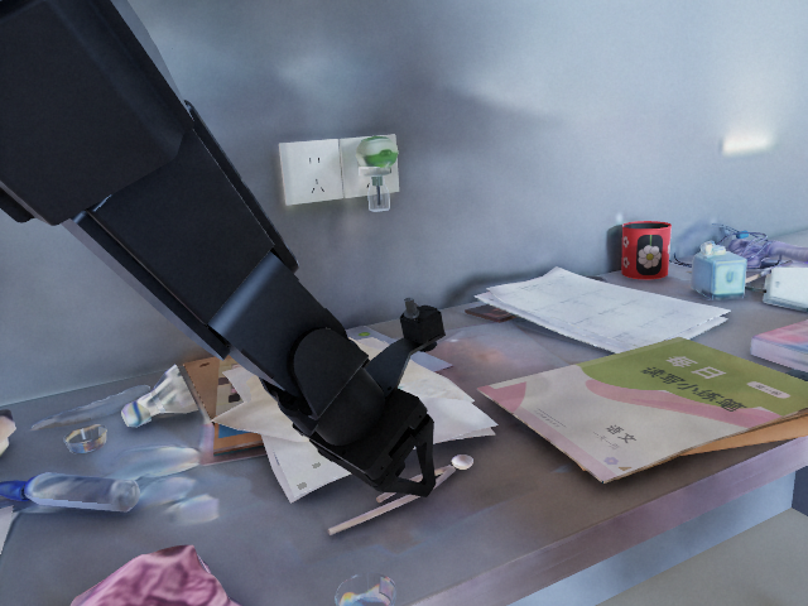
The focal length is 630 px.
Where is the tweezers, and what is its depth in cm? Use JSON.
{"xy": [403, 500], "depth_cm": 52.1}
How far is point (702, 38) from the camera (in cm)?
117.0
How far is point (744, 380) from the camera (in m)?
0.671
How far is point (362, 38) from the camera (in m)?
0.886
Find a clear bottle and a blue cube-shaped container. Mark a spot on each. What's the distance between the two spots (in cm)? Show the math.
Clear bottle: at (100, 494), depth ≈ 53.4 cm
Blue cube-shaped container: at (715, 265), depth ≈ 97.6 cm
Gap in the image plane ≈ 77.1 cm
Depth gap = 97.6 − 53.4 = 44.2 cm
Distance = √(gap in the image plane² + depth gap²) = √(77.1² + 44.2²) = 88.9 cm
